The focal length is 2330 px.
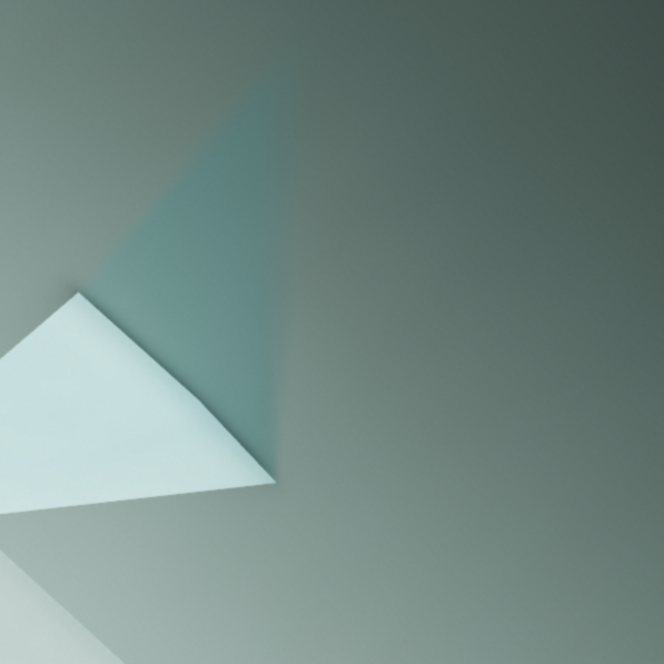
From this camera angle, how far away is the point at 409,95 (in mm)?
392

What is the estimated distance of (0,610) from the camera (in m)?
1.004

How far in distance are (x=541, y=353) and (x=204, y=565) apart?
0.324m

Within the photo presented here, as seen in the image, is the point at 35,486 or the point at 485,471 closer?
the point at 485,471

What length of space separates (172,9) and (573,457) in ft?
0.386

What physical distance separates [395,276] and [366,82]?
6.4 cm

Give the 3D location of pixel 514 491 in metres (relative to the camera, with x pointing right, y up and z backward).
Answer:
(0.039, -0.034, -0.496)

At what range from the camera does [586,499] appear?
0.471 metres

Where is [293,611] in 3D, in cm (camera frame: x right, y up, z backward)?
(-1.2, -8.4, -70.3)

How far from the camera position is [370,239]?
1.476 feet

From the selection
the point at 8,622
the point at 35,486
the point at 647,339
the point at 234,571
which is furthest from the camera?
the point at 8,622

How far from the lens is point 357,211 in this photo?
1.458ft

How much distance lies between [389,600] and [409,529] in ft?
0.200

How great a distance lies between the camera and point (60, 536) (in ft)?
2.834

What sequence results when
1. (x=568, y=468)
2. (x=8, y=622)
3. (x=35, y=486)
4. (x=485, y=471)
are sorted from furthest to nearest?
(x=8, y=622) → (x=35, y=486) → (x=485, y=471) → (x=568, y=468)

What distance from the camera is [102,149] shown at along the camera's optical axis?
0.519 m

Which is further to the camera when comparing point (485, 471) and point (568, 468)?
point (485, 471)

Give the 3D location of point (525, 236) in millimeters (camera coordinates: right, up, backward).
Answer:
(33, 16, -401)

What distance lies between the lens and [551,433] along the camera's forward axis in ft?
1.504

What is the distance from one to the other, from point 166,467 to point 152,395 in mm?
19

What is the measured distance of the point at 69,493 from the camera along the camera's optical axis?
0.606 meters

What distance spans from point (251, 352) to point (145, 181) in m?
0.057

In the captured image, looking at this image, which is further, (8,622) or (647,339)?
(8,622)
